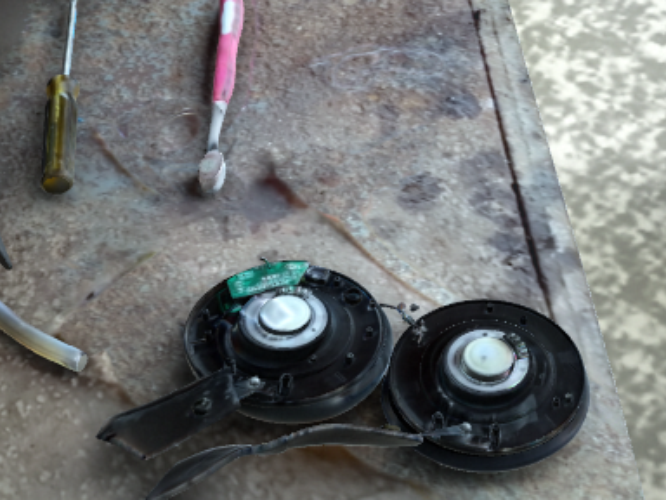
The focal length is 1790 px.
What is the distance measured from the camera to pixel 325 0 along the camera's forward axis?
1.229 metres

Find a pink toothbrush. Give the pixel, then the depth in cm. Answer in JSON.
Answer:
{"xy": [228, 25], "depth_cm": 120.2}

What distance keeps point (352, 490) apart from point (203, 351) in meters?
0.115

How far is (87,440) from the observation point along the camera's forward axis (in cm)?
99.8

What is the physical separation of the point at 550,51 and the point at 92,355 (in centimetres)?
144.5

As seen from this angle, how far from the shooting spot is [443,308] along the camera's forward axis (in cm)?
101.5

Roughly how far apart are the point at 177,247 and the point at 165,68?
16.1 centimetres

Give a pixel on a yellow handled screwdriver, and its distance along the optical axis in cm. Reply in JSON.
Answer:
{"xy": [56, 111], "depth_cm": 114.9}

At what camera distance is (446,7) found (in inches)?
47.71

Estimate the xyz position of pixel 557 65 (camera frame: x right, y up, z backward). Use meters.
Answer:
(0.297, 0.244, -2.362)

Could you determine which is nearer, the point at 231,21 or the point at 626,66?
the point at 231,21

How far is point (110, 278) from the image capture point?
1079mm

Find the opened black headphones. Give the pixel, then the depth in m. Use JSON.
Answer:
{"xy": [498, 408], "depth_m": 0.959}

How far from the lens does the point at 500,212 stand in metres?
1.093

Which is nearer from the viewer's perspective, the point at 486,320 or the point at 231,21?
the point at 486,320

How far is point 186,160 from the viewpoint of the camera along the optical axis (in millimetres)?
1146

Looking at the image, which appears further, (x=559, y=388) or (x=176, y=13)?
(x=176, y=13)

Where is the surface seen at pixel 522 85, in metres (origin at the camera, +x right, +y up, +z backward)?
(0.123, 0.106, -1.159)

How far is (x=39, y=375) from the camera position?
1.032m

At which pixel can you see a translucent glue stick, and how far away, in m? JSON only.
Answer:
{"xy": [9, 323], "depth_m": 1.045}

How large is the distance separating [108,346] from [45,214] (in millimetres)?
120
